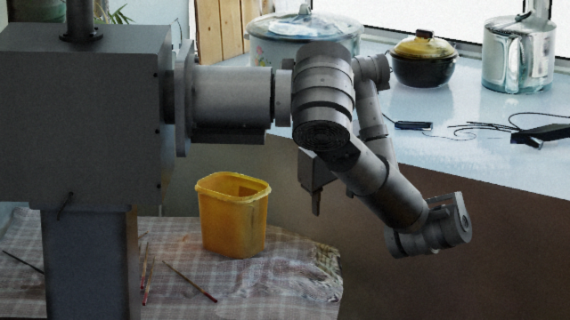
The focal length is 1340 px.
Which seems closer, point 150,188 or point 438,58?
point 150,188

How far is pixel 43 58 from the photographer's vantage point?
207.6cm

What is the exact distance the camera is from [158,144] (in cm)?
211.9

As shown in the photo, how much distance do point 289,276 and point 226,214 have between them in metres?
0.19

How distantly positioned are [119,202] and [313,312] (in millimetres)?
570

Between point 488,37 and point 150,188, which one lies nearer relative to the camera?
point 150,188

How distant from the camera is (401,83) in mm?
3297

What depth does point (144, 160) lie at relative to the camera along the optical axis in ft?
6.99

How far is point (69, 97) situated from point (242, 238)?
0.77 meters

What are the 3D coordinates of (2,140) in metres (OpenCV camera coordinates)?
(-0.451, -0.031, 2.129)

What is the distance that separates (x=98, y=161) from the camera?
84.02 inches

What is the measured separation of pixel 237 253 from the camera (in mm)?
2795

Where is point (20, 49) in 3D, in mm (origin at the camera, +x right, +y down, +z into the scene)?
(-412, -173, 2083)

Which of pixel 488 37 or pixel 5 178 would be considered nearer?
pixel 5 178

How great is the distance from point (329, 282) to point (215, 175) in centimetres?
36.2

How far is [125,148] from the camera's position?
83.62 inches

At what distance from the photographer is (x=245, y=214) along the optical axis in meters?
2.76

